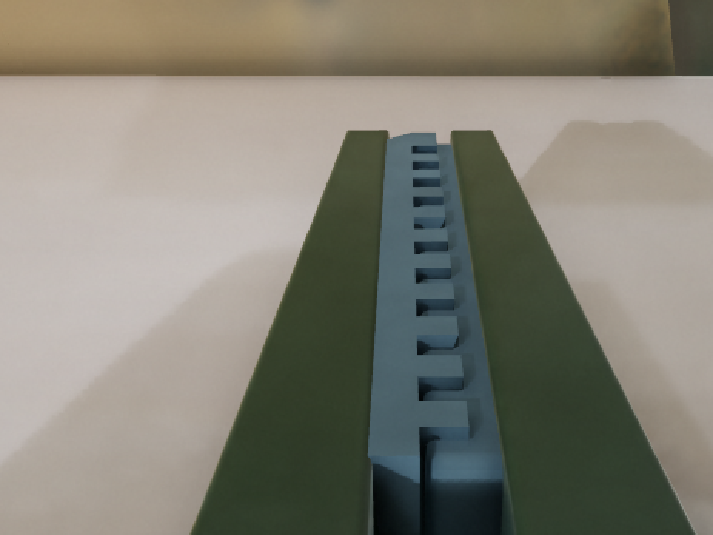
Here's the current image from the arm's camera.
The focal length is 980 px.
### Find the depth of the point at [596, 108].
about 13.9 centimetres

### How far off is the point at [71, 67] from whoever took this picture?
about 15.6 centimetres

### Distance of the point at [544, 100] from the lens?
about 14.2 centimetres

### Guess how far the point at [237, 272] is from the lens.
about 10.7 centimetres

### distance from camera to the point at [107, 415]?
about 8.9 centimetres

